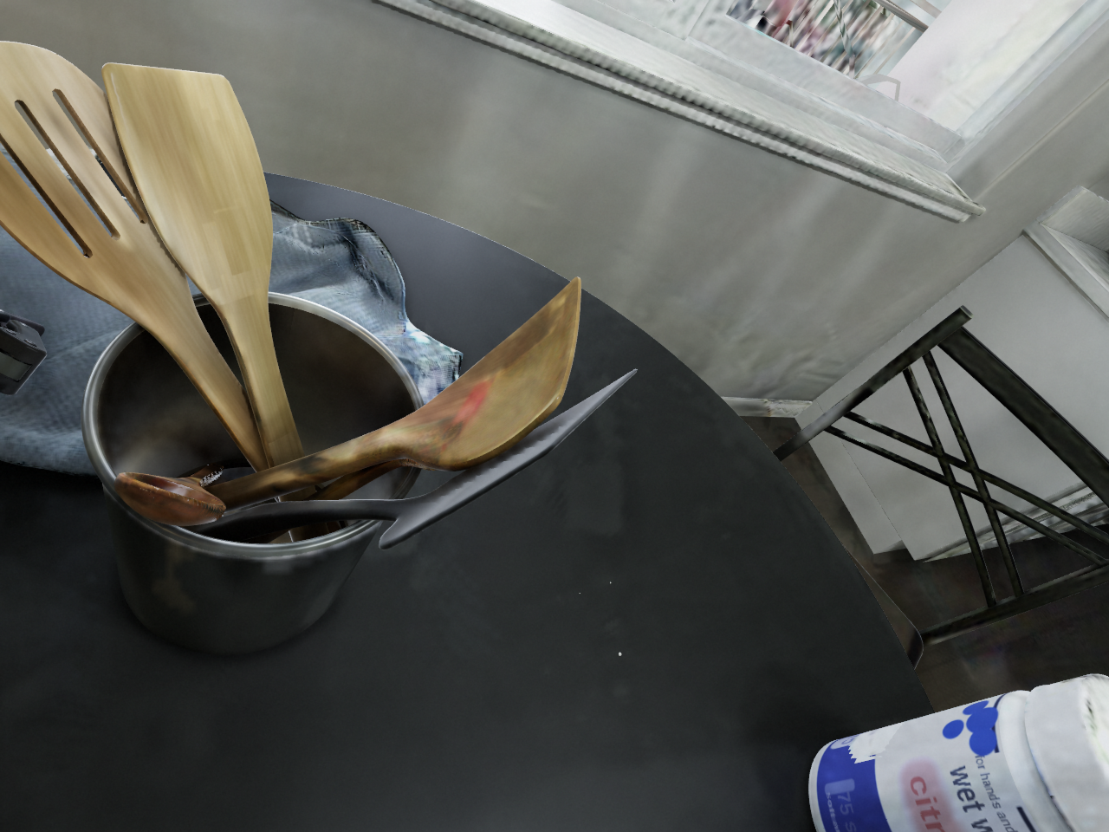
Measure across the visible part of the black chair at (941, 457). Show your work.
True size ≈ 44.7 cm
Opposite edges: (882, 367), (1039, 607)
Size in pixels = sqrt((1039 - 882)^2 + (607 - 367)^2) = 287 px
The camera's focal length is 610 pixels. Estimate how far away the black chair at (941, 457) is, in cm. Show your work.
Depth = focal length * true size / size in pixels = 610 * 44.7 / 287 = 95.0 cm
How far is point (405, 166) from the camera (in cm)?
95.1
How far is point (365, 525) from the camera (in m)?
0.27
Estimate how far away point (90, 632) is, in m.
0.33
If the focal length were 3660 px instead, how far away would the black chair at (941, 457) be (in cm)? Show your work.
Depth = focal length * true size / size in pixels = 3660 * 44.7 / 287 = 570.0 cm
